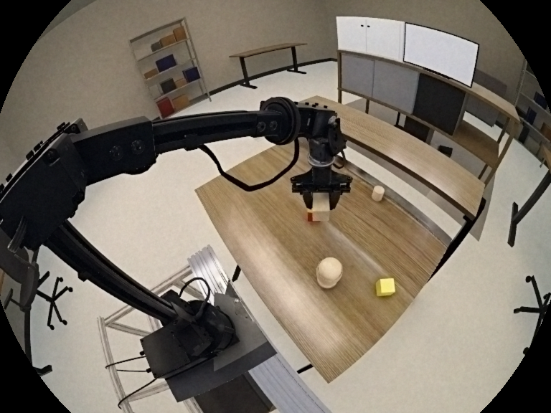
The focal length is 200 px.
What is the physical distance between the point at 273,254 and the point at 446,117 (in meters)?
1.53

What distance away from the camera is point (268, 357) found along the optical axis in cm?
28.9

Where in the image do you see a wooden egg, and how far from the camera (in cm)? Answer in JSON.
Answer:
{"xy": [327, 270], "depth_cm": 32.0}

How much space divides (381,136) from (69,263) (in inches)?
23.58

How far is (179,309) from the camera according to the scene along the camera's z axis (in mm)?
219

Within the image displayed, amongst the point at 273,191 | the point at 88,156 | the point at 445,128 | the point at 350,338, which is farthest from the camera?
the point at 445,128

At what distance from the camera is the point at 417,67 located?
3.022 ft

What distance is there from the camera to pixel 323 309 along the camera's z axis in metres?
0.34

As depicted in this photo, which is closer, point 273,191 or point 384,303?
point 384,303

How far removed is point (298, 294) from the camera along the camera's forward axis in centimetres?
37.2

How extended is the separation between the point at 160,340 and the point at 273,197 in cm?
44.2

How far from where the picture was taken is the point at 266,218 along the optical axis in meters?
0.51

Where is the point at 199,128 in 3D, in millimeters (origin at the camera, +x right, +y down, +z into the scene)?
(-55, -57, 132)

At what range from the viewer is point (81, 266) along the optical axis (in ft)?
0.31

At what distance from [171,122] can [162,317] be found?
207 millimetres

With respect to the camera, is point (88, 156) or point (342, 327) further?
point (342, 327)

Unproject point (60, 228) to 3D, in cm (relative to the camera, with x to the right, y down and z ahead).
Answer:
(-13.7, 1.4, 7.4)

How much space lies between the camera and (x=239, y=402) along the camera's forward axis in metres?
0.39
